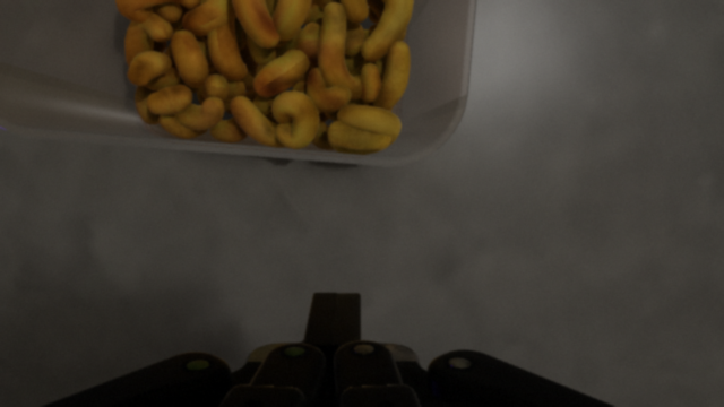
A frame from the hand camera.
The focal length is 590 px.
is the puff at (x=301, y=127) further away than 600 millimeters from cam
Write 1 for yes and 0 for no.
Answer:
0
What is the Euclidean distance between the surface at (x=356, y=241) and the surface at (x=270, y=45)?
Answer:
120 millimeters
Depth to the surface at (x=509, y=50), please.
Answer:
338 millimeters
